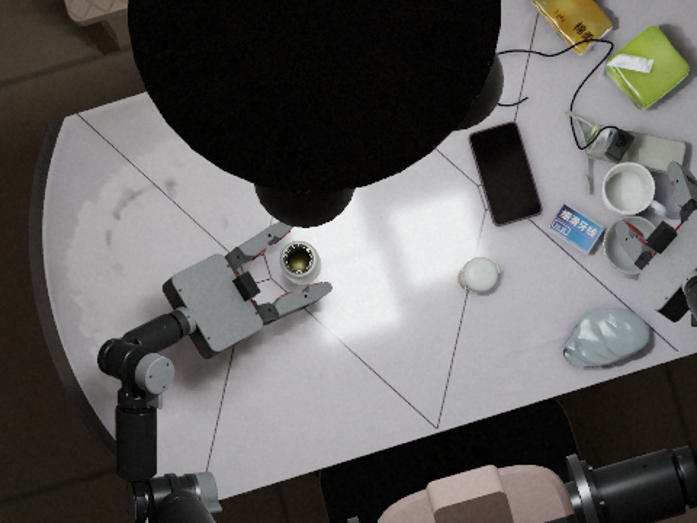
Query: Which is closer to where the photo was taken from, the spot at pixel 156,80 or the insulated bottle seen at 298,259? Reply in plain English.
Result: Pretty sure it's the spot at pixel 156,80.
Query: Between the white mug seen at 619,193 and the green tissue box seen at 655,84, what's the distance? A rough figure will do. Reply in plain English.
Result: Estimated: 0.2 meters.
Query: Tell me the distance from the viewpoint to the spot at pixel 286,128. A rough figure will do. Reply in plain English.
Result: It's 2.7 meters away.
